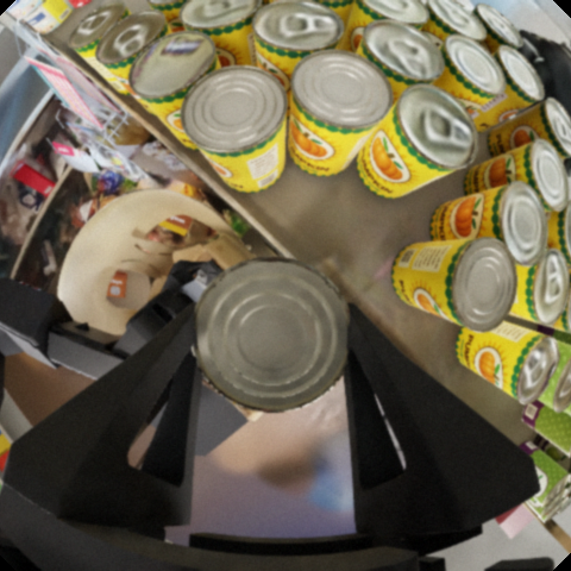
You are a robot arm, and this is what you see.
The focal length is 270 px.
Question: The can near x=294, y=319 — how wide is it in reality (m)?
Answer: 0.051

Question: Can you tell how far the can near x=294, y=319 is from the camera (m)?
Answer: 0.088

